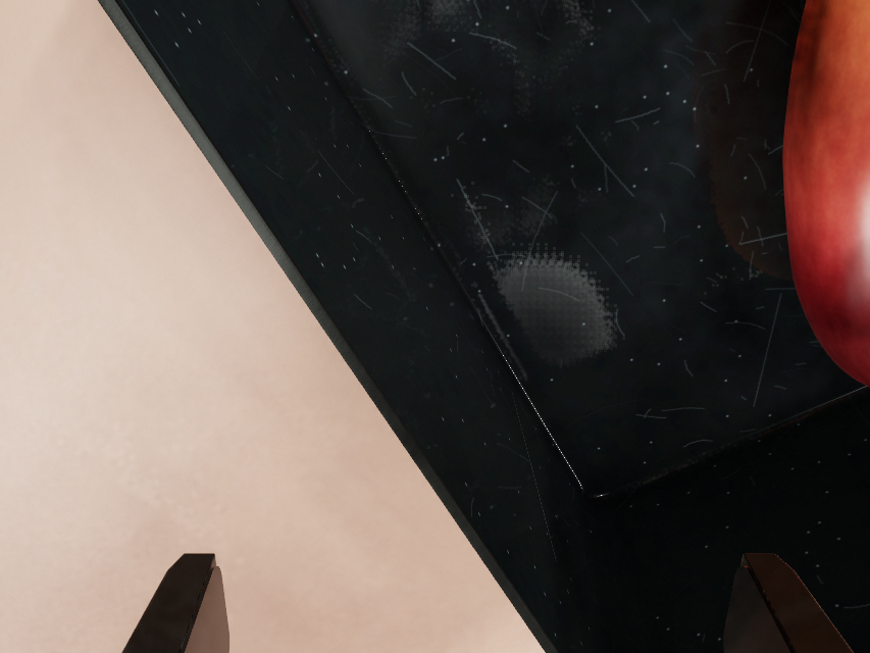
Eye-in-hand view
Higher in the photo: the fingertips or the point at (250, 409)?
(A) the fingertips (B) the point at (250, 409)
B
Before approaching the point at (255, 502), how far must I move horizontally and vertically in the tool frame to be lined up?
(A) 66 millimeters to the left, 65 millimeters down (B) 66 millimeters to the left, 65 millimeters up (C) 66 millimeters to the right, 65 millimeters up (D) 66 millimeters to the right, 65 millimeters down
A
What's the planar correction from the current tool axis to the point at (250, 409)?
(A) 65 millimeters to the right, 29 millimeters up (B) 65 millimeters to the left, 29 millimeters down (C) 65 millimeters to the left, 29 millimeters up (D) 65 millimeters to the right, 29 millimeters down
B
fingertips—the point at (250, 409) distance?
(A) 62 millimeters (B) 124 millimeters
B
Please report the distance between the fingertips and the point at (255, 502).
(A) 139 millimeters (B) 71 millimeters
A
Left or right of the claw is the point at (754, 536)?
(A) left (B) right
B
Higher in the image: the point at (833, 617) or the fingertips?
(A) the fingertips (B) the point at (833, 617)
A
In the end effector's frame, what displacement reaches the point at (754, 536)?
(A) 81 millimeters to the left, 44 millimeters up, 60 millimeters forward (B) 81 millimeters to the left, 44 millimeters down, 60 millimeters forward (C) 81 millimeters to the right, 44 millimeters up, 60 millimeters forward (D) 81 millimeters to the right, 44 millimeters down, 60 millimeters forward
D
